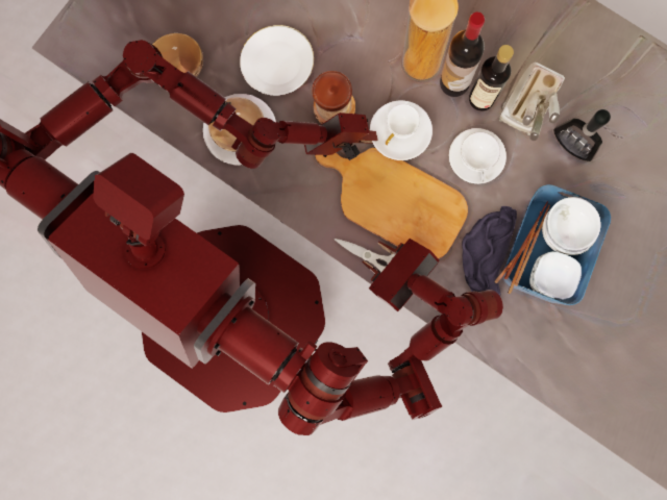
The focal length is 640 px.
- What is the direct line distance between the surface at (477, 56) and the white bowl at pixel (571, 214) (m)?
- 0.41 m
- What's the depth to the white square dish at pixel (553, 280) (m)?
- 1.43 m
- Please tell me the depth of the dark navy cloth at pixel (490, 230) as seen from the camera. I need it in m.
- 1.50 m
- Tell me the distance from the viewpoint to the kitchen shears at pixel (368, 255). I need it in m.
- 1.49 m
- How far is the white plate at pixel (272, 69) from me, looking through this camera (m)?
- 1.56 m
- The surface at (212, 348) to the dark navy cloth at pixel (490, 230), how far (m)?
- 0.72 m
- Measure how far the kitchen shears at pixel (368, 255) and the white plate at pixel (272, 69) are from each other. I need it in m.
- 0.51 m
